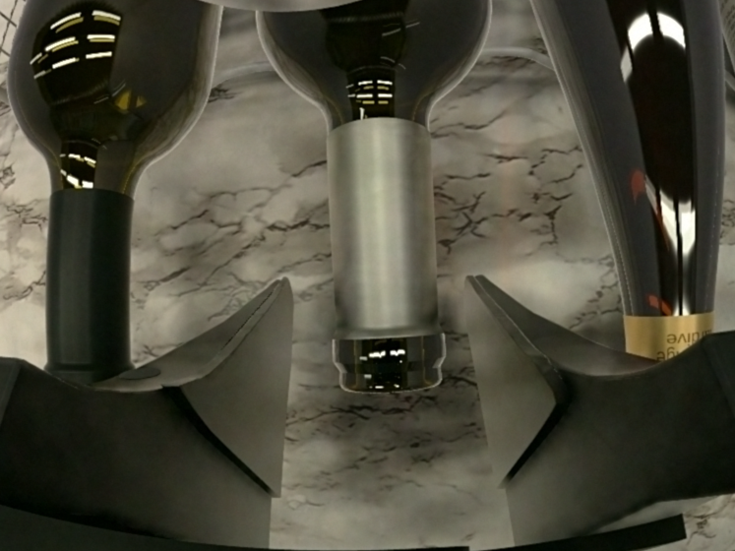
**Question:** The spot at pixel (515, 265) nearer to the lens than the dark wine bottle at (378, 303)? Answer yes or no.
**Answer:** no

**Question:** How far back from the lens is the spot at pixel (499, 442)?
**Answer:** roughly 10.9 centimetres

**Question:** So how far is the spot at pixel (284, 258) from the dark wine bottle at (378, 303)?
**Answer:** roughly 7.2 centimetres

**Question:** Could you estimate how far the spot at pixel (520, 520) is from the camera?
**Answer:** roughly 10.1 centimetres

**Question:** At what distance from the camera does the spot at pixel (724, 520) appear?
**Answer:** roughly 15.1 centimetres

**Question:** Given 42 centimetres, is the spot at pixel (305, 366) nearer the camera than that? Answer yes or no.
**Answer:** yes

